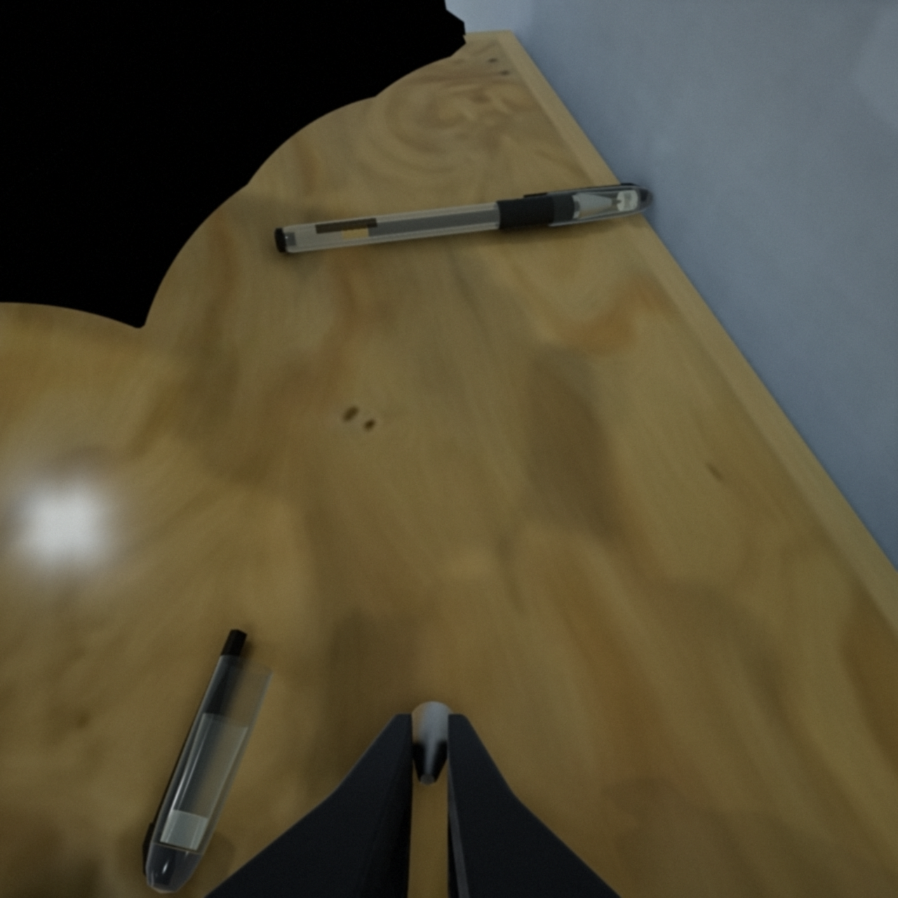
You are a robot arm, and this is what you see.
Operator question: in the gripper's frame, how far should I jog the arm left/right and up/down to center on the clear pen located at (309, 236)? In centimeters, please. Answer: Left 4.8 centimeters; up 9.4 centimeters
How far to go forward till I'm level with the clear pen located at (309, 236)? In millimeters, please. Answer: 151 millimeters
